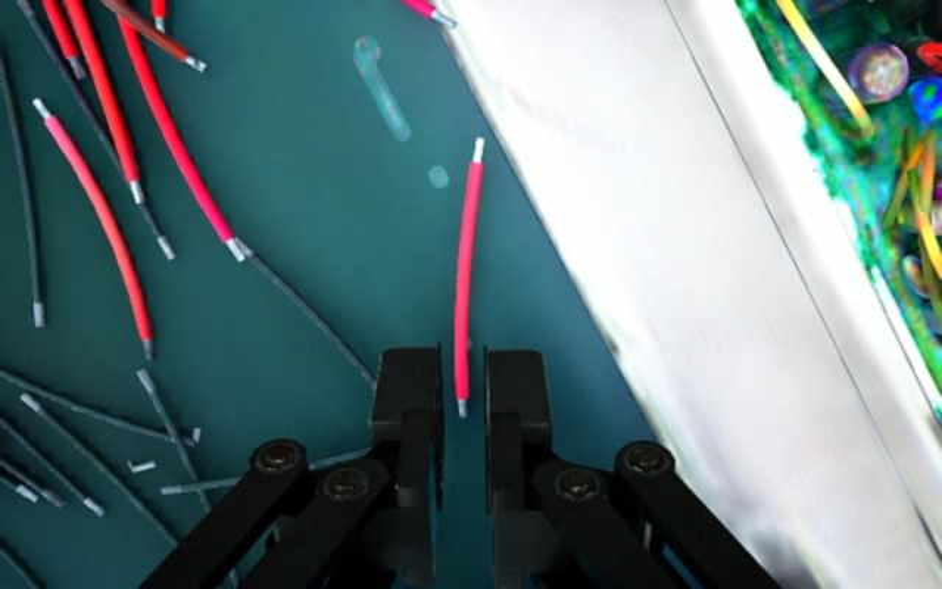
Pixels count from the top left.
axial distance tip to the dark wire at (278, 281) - 2.7 cm.
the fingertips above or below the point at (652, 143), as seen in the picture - Below.
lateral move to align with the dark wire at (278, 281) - 3.3 cm left.
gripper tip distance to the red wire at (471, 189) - 3.7 cm.
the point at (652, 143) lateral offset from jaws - 3.5 cm right.
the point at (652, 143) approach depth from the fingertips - 4.8 cm.
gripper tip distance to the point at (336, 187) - 4.5 cm.
